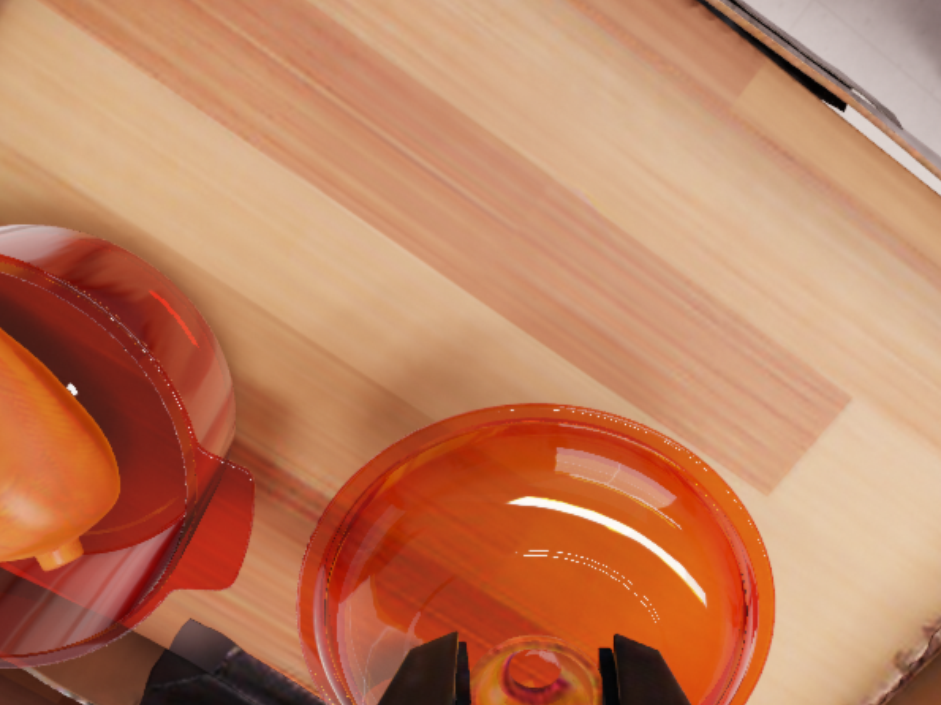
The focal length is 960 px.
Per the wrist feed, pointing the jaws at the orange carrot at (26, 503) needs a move up.
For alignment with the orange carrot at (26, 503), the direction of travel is left.
